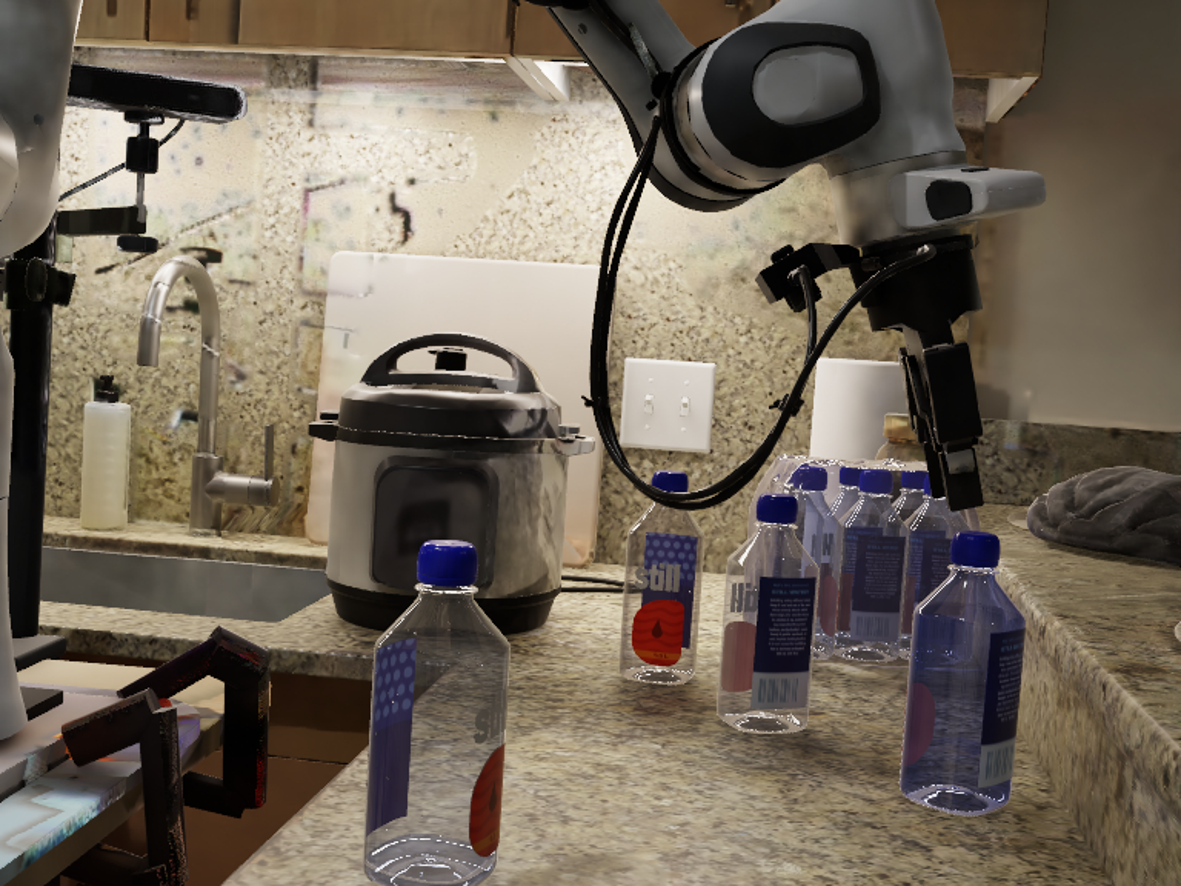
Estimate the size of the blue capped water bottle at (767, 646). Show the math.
Real span ≈ 15.9 cm
Edge pixels: (761, 733), (776, 522)
Span in pixels = √((776 − 761)² + (733 − 522)²) = 212 px
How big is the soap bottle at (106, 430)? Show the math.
Real span ≈ 20.2 cm
Edge pixels: (103, 532), (108, 375)
Span in pixels = √((108 − 103)² + (532 − 375)²) = 157 px
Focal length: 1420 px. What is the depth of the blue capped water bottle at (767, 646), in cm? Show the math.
Distance = focal length × real span / span in pixels = 1420 × 15.9 / 212 = 106.5 cm
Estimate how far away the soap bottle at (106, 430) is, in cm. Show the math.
Distance = focal length × real span / span in pixels = 1420 × 20.2 / 157 = 182.7 cm
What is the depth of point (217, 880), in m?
1.310
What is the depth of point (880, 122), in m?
0.873
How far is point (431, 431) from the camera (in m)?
1.303
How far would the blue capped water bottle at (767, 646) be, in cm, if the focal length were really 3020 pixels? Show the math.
Distance = focal length × real span / span in pixels = 3020 × 15.9 / 212 = 226.5 cm
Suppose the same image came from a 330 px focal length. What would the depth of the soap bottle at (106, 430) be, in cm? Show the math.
Distance = focal length × real span / span in pixels = 330 × 20.2 / 157 = 42.5 cm
